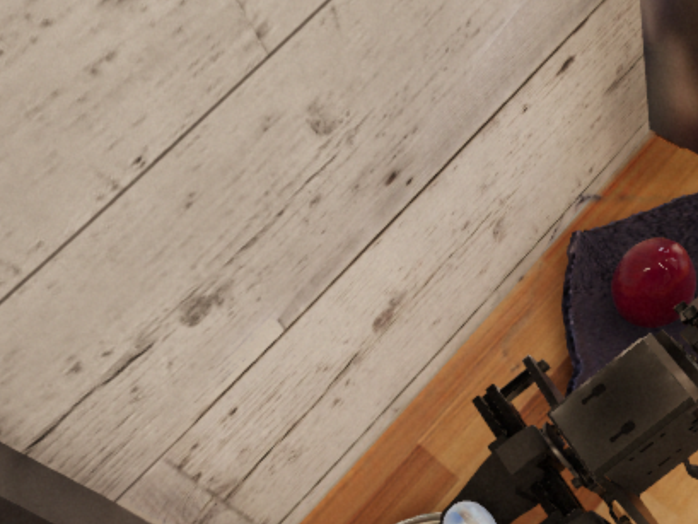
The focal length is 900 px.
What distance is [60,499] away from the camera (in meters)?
0.30

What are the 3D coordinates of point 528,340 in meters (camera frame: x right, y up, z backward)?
(0.092, -0.040, -0.453)

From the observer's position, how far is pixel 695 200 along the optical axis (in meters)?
0.45

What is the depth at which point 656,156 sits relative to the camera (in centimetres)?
48.7

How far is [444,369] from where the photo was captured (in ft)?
1.51

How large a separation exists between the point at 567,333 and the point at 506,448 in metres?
0.14

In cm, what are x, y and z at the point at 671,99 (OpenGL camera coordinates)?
(17.0, 8.5, -46.1)

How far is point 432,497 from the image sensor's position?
427 mm

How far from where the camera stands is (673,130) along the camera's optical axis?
1.576 feet

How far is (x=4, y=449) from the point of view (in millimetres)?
288

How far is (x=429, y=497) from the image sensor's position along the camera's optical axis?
42.7 centimetres

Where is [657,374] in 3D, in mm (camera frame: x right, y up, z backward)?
(96, -35, -272)

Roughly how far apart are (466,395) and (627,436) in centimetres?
18.2

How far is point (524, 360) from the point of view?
332 millimetres
